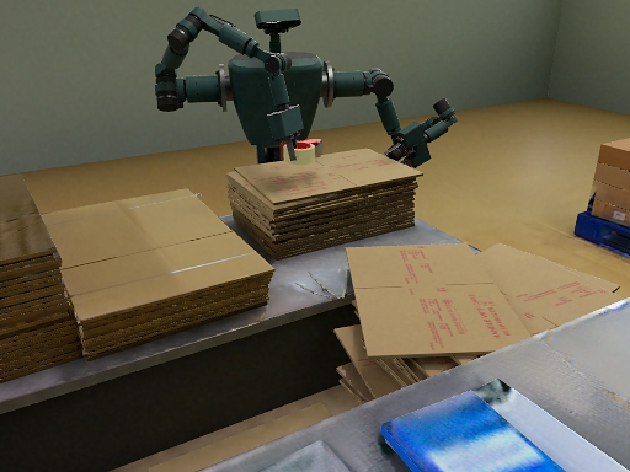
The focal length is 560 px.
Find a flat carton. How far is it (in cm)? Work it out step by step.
Pixel: (423, 289)
Edges: (355, 303), (503, 297)
Size in the image = sqrt((503 - 355)^2 + (303 - 297)^2) = 148 px
Actual size: about 36.4 cm
Depth = focal length * actual size / size in the image = 560 * 36.4 / 148 = 137.7 cm
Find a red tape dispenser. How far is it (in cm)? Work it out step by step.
Pixel: (313, 151)
Edges: (280, 151), (322, 151)
Size in the image = 322 - 280 = 42 px
Actual size: about 13.4 cm
Depth = focal length * actual size / size in the image = 560 * 13.4 / 42 = 178.7 cm
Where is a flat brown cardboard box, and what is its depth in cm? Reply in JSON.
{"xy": [286, 176], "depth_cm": 186.6}
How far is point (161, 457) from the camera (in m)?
1.44
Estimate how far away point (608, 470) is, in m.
0.75
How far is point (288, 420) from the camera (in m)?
1.55
